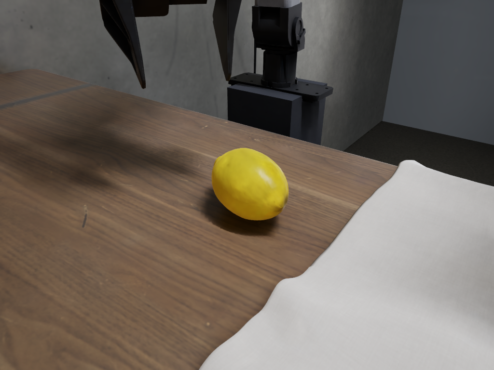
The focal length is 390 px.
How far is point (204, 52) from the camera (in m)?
1.258
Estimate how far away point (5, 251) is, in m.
0.309
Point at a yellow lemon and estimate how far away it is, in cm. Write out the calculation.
Pixel: (266, 187)
Edges: (235, 213), (264, 154)
Size in pixels = √((264 - 235)² + (213 - 154)²) = 66 px
Real size ≈ 5.7 cm
Distance = focal length · real size / size in pixels = 390 · 5.7 / 66 = 33.7 cm
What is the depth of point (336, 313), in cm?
24.0
